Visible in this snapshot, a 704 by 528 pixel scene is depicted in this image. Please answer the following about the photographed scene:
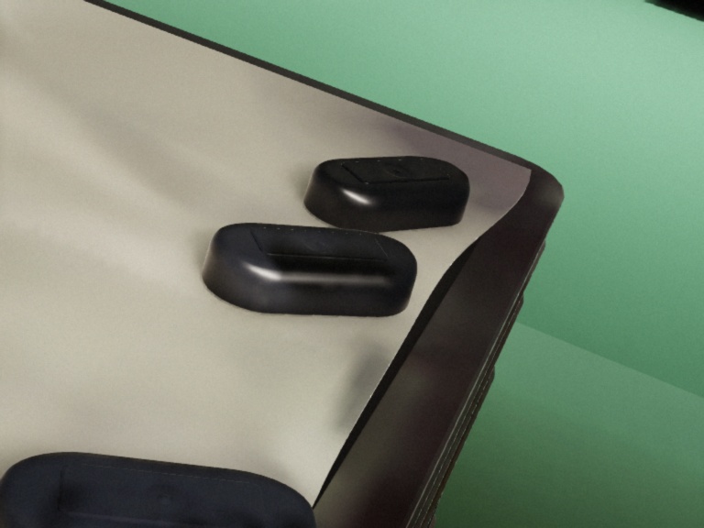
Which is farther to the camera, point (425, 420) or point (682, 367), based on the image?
point (682, 367)

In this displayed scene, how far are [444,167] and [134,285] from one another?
12.4 cm

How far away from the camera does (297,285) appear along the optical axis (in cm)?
28.9

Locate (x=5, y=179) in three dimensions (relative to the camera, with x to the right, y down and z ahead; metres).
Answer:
(-0.093, -0.023, 0.317)

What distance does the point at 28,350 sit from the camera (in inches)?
9.92

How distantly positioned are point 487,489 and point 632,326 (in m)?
0.493

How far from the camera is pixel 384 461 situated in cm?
25.4

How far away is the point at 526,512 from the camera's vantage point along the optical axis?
3.801ft

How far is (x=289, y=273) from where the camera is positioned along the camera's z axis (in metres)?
0.288

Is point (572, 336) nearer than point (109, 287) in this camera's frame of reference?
No

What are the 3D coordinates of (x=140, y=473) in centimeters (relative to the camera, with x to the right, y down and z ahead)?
(-3.7, 3.7, 20.6)

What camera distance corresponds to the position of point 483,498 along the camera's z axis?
1161 mm

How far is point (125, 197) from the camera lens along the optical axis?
1.068 feet

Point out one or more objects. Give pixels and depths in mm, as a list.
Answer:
- black shell [240,278]: 286 mm

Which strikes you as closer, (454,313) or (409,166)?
(454,313)

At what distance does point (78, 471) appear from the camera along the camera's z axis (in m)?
0.202

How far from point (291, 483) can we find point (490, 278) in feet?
0.423

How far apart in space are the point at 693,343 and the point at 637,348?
0.350 feet
